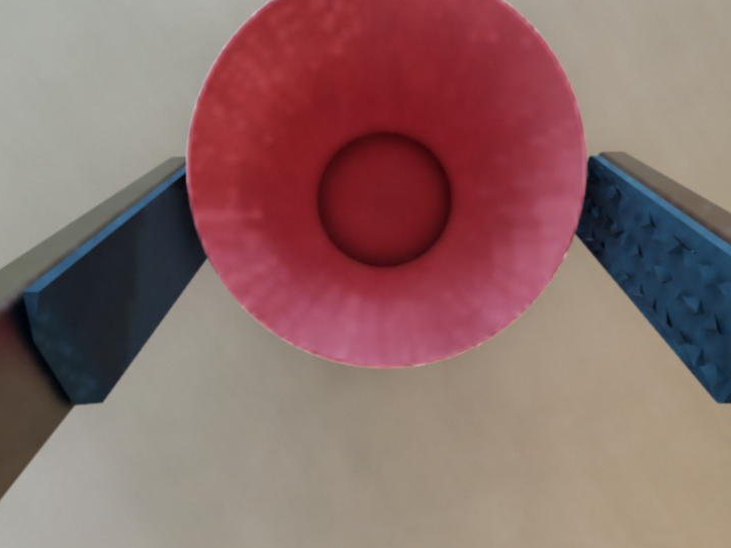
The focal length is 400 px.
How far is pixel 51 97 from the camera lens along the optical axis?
158mm

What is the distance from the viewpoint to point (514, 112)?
9.0 centimetres

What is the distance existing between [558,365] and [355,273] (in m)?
0.092

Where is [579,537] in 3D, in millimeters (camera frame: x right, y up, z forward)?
(90, -109, 169)

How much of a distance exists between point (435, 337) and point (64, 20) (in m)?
0.186

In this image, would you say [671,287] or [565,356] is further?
[565,356]

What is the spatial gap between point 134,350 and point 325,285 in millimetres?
55

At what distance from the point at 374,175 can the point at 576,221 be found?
0.302 ft

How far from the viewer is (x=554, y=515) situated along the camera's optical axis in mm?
169

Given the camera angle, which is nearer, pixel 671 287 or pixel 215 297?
pixel 671 287

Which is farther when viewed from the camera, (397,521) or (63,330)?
(397,521)

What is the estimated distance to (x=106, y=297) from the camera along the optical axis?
2.37 inches

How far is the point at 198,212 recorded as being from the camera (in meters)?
0.078

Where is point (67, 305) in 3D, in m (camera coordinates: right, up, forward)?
(-0.038, -0.004, 0.053)

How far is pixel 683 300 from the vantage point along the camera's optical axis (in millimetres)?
60

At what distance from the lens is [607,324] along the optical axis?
0.519 ft

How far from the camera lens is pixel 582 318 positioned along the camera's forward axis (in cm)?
15.9
